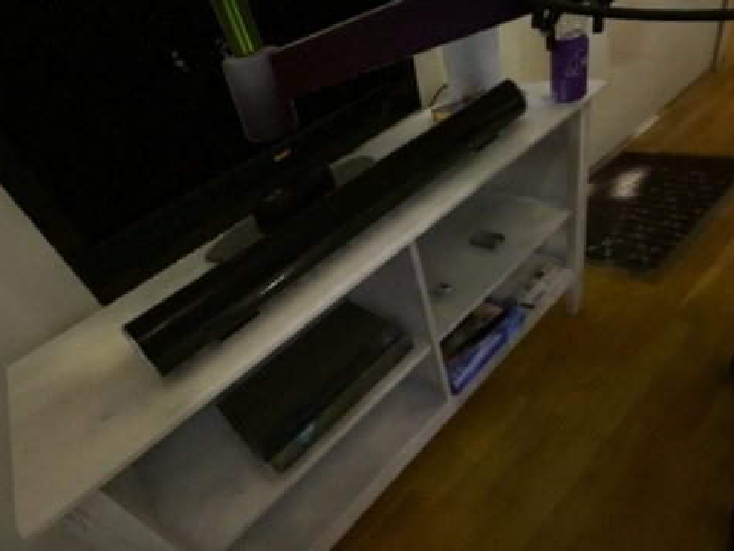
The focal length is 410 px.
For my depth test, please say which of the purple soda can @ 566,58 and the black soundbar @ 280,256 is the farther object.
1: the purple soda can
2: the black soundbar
1
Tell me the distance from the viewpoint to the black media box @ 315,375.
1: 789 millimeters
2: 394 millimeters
1
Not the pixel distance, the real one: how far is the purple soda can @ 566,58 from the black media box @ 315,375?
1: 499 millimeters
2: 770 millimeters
2
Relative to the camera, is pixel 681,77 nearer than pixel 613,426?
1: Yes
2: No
2
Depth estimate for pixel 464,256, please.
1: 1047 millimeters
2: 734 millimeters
1
